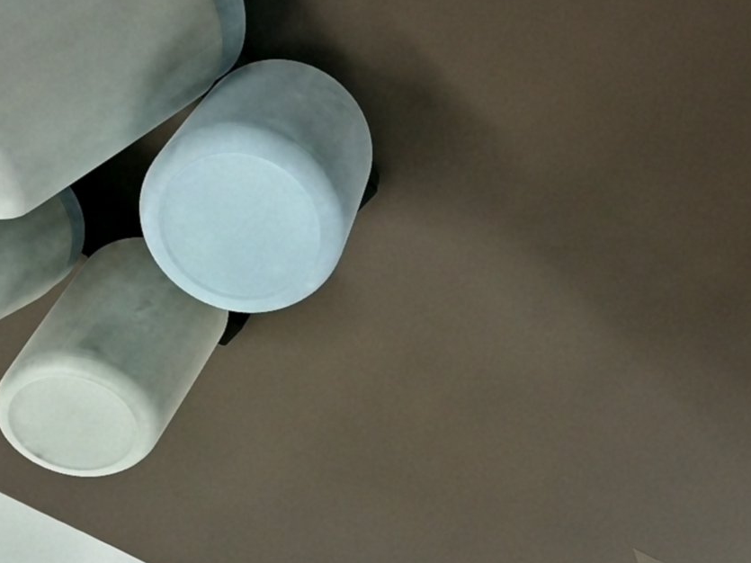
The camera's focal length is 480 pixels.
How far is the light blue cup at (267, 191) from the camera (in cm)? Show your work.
Actual size ≈ 5.6 cm
Edge pixels: (182, 123), (342, 251)
Apparent size = √((342 - 182)² + (251 - 123)²) = 205 px
Depth = focal length × actual size / apparent size = 480 × 5.6 / 205 = 13.1 cm
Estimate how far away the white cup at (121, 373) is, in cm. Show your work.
Actual size ≈ 6.1 cm
Edge pixels: (44, 318), (175, 411)
Apparent size = √((175 - 44)² + (411 - 318)²) = 161 px
Depth = focal length × actual size / apparent size = 480 × 6.1 / 161 = 18.2 cm
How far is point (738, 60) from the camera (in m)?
0.21
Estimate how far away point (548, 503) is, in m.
0.36
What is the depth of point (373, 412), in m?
0.32
